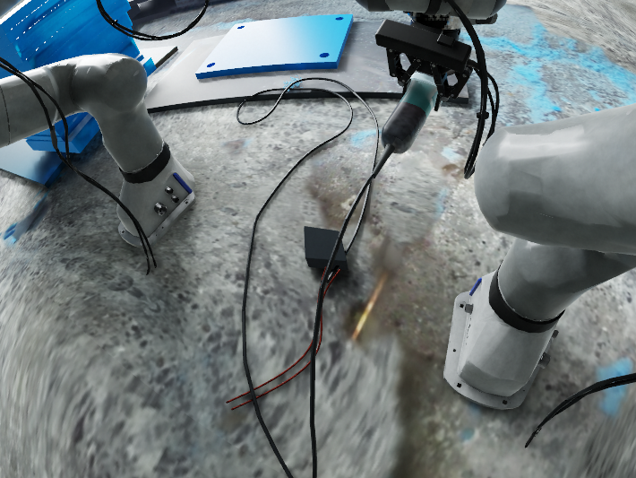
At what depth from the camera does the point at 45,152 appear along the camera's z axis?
3.475 ft

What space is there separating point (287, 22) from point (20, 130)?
1017 millimetres

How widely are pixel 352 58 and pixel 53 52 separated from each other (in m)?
0.83

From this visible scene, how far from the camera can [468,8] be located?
30.9 centimetres

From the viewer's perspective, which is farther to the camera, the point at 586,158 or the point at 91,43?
the point at 91,43

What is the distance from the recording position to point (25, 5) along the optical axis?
54.3 cm

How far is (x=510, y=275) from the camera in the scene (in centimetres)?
39.4

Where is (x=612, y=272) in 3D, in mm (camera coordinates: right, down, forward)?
(292, 28, 277)

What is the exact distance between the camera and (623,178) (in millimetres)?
159

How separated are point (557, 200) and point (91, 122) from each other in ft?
3.85

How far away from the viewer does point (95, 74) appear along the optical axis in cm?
47.0

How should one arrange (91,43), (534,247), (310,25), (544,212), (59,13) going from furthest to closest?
(310,25) → (91,43) → (59,13) → (534,247) → (544,212)

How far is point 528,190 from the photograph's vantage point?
0.777 ft

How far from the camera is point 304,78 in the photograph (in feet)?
3.05

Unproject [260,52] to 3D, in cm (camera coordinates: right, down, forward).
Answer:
(-18.9, -59.4, 104.9)

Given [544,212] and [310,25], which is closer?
[544,212]

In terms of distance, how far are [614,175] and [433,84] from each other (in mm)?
455

